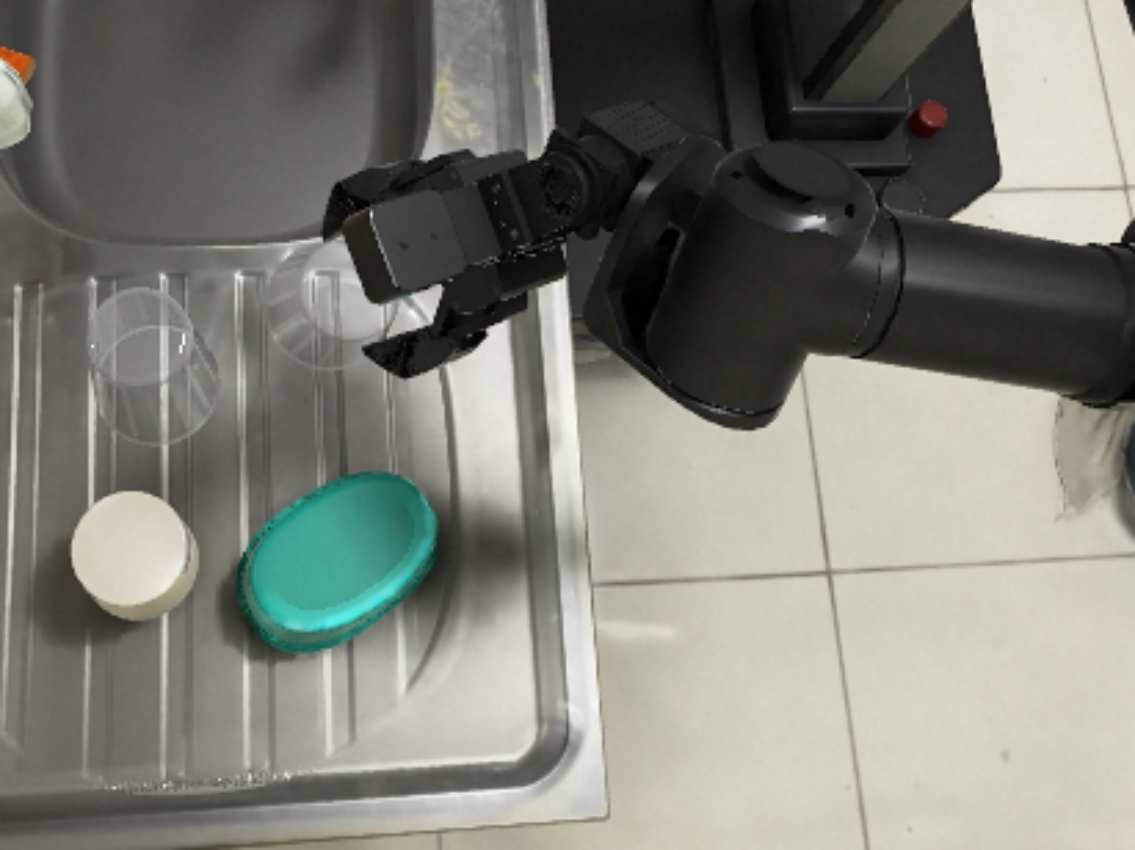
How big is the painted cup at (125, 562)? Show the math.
Physical size ≈ 7.1 cm
Edge pixels: (89, 593), (179, 518)
Size in pixels = √((179 − 89)² + (593 − 518)²) = 117 px
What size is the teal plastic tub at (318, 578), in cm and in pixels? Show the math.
Physical size ≈ 14.7 cm
Edge pixels: (248, 620), (427, 501)
Size in pixels = √((427 − 248)² + (620 − 501)²) = 215 px
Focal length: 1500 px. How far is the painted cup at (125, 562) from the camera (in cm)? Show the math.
Depth = focal length × physical size ÷ size in pixels = 1500 × 7.1 ÷ 117 = 91.0 cm
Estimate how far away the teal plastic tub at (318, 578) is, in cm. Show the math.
Depth = focal length × physical size ÷ size in pixels = 1500 × 14.7 ÷ 215 = 102.6 cm
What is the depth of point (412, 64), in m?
1.259
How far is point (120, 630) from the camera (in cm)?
101.5
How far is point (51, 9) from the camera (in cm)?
126.4
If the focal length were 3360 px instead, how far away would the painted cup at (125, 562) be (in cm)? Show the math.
Depth = focal length × physical size ÷ size in pixels = 3360 × 7.1 ÷ 117 = 203.9 cm
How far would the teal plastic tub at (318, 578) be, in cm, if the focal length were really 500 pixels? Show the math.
Depth = focal length × physical size ÷ size in pixels = 500 × 14.7 ÷ 215 = 34.2 cm
